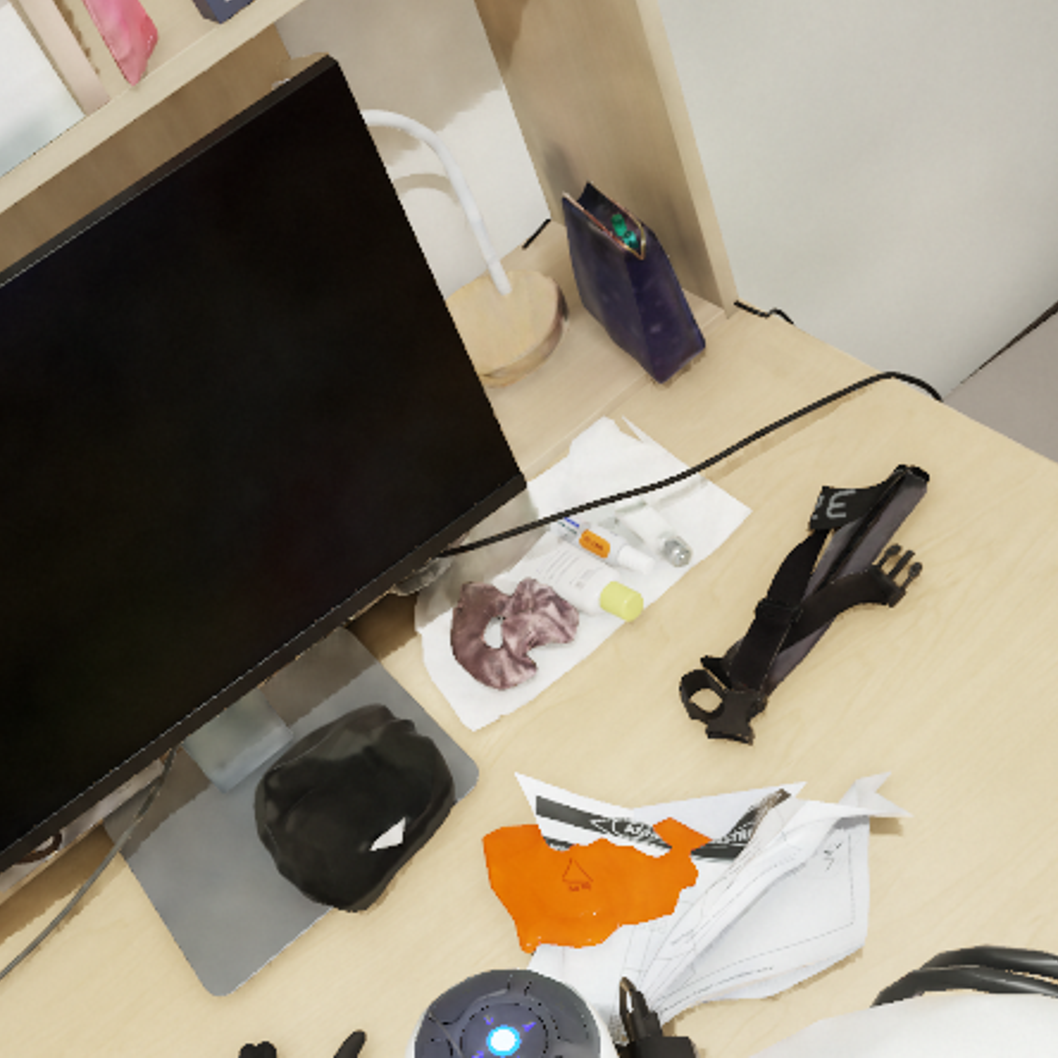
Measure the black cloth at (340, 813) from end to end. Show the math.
Actual span ≈ 14.0 cm
Opposite edges: (283, 878), (416, 729)
Span in pixels = √((416 − 283)² + (878 − 729)²) = 200 px
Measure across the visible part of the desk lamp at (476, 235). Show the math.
Actual span ≈ 23.2 cm
Opposite edges: (429, 128), (535, 368)
Span in pixels = √((535 − 429)² + (368 − 128)²) = 262 px
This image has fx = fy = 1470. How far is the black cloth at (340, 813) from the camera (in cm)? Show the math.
Depth = focal length × actual span ÷ span in pixels = 1470 × 14.0 ÷ 200 = 102.9 cm
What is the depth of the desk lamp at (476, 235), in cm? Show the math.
Depth = focal length × actual span ÷ span in pixels = 1470 × 23.2 ÷ 262 = 130.2 cm
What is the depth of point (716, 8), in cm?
144.8
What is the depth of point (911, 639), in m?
1.016
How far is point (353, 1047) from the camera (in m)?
0.955
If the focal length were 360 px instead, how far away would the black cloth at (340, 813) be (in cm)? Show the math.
Depth = focal length × actual span ÷ span in pixels = 360 × 14.0 ÷ 200 = 25.2 cm
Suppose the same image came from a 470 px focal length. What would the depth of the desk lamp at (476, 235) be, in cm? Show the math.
Depth = focal length × actual span ÷ span in pixels = 470 × 23.2 ÷ 262 = 41.6 cm
